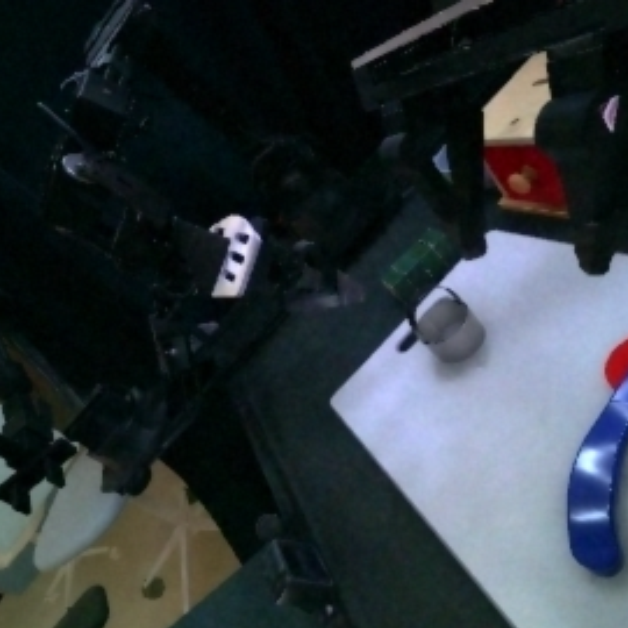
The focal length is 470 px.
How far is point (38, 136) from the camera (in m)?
0.749
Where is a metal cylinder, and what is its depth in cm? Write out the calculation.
Pixel: (461, 350)
Endpoints: (414, 294), (474, 354)
Apparent size = √((474 - 414)² + (354 - 294)²) = 85 px
Actual size ≈ 8.1 cm
Distance from the camera = focal length × actual size / apparent size = 470 × 8.1 / 85 = 44.8 cm
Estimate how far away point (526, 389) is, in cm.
38.0
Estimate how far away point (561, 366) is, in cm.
37.1
